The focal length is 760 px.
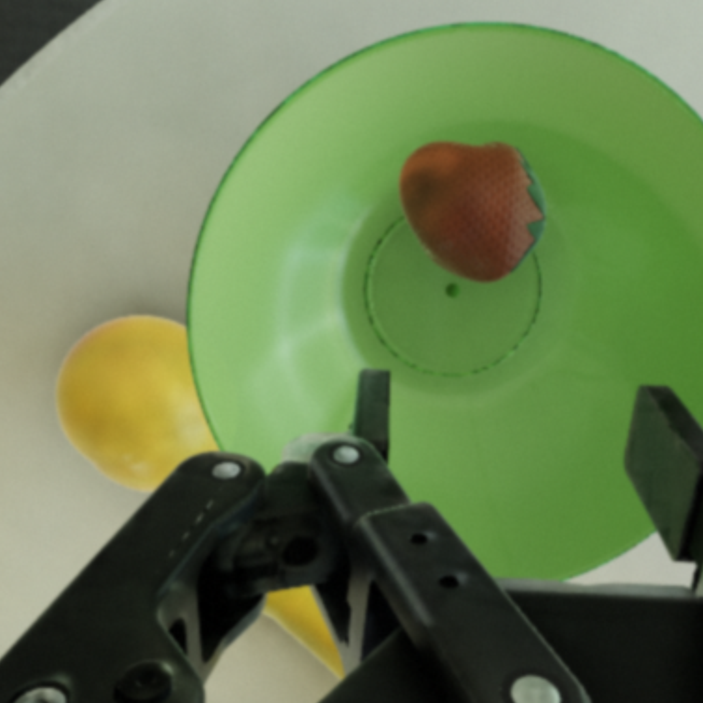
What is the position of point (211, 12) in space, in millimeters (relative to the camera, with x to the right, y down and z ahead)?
(-47, -115, 264)

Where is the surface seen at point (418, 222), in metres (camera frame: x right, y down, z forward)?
(0.021, -0.040, 0.238)

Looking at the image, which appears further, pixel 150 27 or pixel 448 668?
pixel 150 27

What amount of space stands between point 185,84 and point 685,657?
244 mm

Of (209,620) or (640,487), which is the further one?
(640,487)

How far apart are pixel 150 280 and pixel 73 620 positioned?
211mm

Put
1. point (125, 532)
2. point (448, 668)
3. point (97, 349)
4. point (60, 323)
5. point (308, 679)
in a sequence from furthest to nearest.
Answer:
point (308, 679) > point (60, 323) > point (97, 349) > point (125, 532) > point (448, 668)

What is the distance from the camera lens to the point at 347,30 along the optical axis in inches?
10.35

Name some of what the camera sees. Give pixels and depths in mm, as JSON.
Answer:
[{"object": "strawberry", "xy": [485, 222], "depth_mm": 231}]

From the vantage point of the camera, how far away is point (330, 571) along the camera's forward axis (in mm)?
125

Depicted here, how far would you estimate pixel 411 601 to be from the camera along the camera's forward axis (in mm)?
87

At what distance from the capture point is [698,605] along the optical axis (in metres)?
0.10

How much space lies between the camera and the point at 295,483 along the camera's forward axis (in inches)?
4.92

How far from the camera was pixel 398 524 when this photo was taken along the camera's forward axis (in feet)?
0.32

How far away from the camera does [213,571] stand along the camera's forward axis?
0.12 meters

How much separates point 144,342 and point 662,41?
201 mm

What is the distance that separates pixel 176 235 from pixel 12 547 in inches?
5.77

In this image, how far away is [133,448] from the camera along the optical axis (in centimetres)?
23.9
